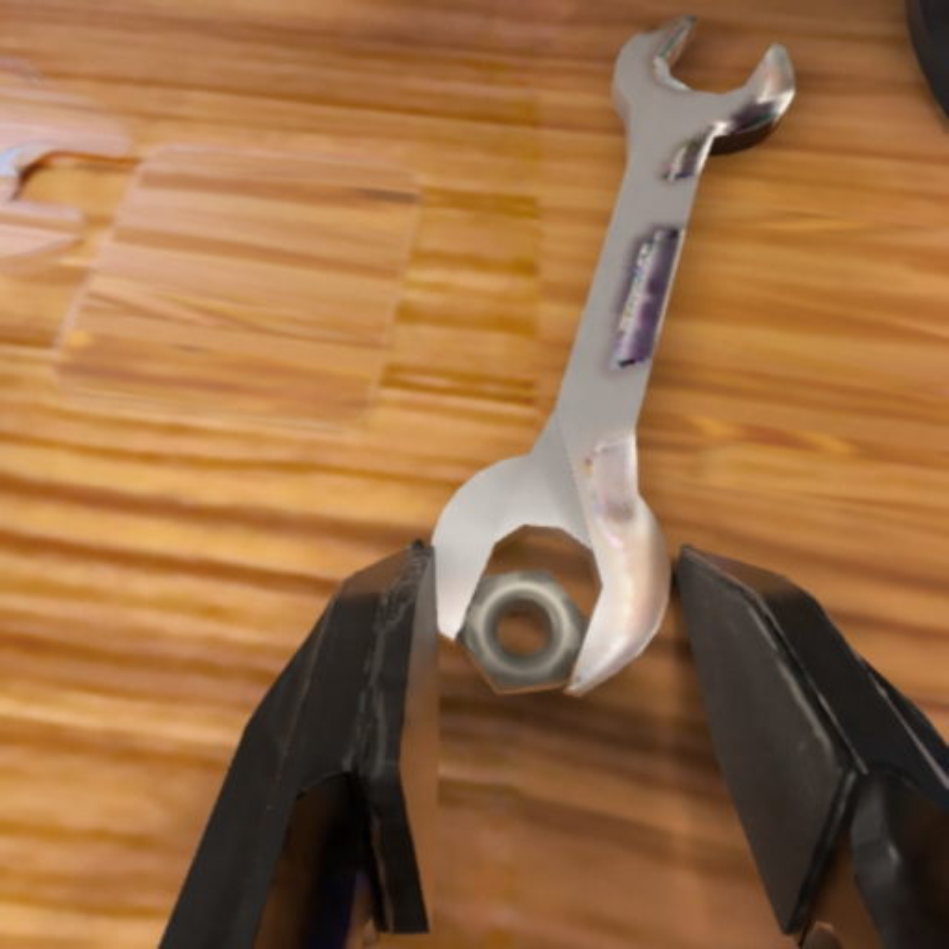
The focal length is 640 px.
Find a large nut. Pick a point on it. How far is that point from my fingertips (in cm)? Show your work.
Where the fingertips would meet: at (551, 556), depth ≈ 10.9 cm
Large nut: at (519, 671), depth ≈ 9.6 cm
Ahead = object depth − fingertip depth = 9.6 − 10.9 = -1.3 cm
Right of the fingertips ≈ -0.6 cm
Down from the fingertips ≈ 1.6 cm
Straight-line distance = √(ahead² + right² + down²) = √((-1.3)² + (-0.6)² + 1.6²) = 2.1 cm
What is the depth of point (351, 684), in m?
0.065
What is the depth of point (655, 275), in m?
0.130
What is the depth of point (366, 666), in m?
0.068
